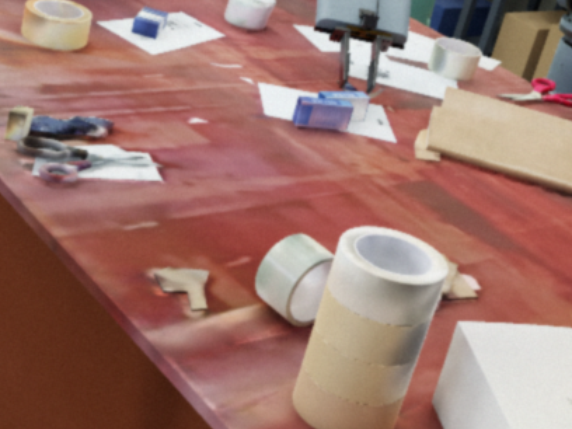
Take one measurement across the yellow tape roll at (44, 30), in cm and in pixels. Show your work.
Real size: about 10.5 cm
Opposite edges: (23, 18), (89, 29)
Size in pixels = sqrt((89 - 23)^2 + (29 - 18)^2) = 67 px
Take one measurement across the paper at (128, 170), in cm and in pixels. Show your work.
Real size: about 9.7 cm
Opposite edges: (87, 169), (158, 172)
Size in pixels = sqrt((158 - 87)^2 + (172 - 169)^2) = 71 px
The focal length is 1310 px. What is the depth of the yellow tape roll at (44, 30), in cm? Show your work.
Depth = focal length * real size / size in pixels = 1310 * 10.5 / 67 = 205.3 cm
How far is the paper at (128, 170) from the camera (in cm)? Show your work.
Depth = focal length * real size / size in pixels = 1310 * 9.7 / 71 = 179.0 cm
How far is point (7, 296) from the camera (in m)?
1.83
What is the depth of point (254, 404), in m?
1.33
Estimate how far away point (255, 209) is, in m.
1.73
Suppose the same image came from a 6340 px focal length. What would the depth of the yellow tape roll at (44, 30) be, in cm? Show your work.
Depth = focal length * real size / size in pixels = 6340 * 10.5 / 67 = 993.6 cm
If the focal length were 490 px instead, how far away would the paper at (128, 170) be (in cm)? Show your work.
Depth = focal length * real size / size in pixels = 490 * 9.7 / 71 = 66.9 cm
